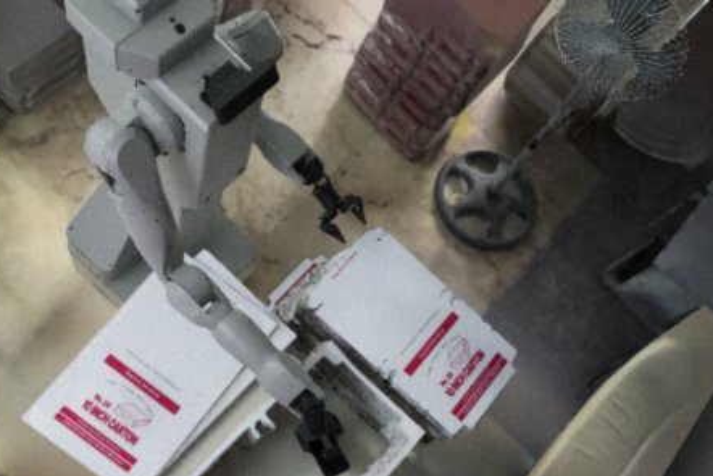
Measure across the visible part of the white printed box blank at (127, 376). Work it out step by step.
Actual size ~ 34.4 cm
Edges: (93, 346), (185, 429)
Size in the image = sqrt((185 - 93)**2 + (429 - 346)**2) = 124 px
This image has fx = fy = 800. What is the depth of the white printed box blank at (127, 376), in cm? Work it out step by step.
Depth = focal length * actual size / size in the image = 800 * 34.4 / 124 = 221.9 cm
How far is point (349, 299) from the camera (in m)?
2.337
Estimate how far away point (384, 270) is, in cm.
238.2
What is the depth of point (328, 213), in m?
2.275
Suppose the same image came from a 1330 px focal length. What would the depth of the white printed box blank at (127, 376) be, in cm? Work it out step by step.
Depth = focal length * actual size / size in the image = 1330 * 34.4 / 124 = 369.0 cm
